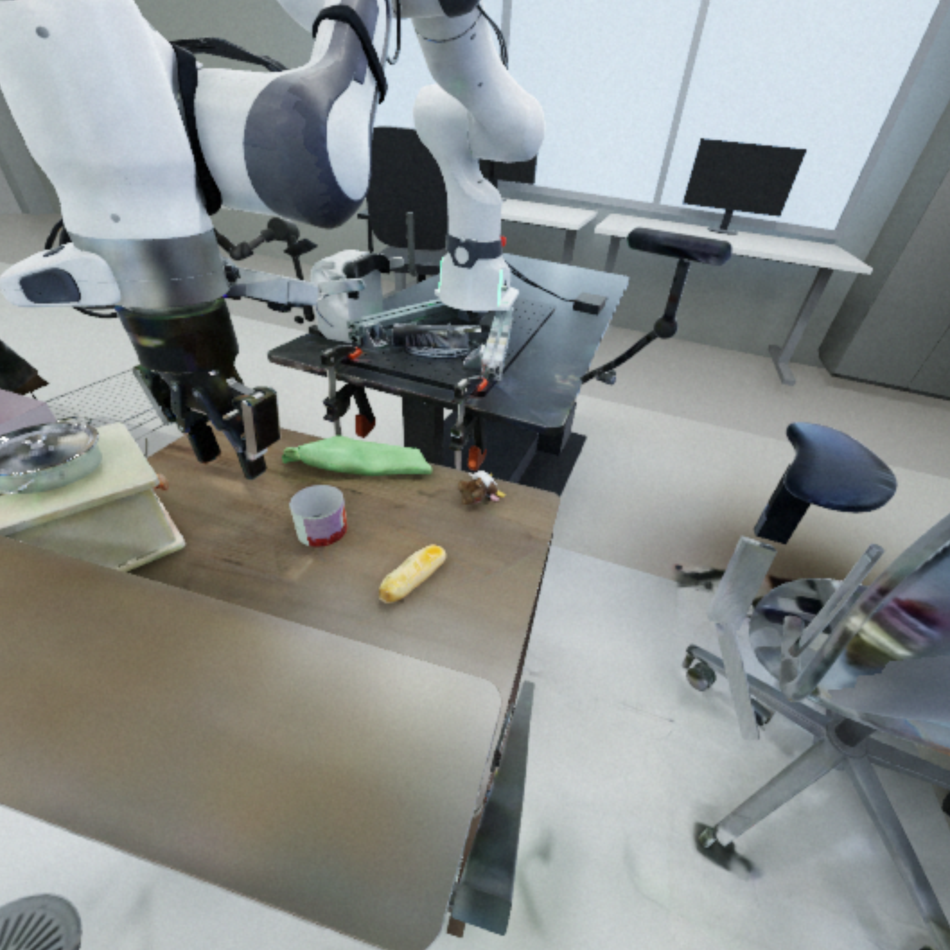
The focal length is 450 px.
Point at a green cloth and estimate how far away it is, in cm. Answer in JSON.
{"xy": [404, 458], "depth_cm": 73.0}
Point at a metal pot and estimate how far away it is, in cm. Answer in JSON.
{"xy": [94, 460], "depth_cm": 49.4}
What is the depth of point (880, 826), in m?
0.889
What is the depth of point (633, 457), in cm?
215.1
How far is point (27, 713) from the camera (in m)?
0.290
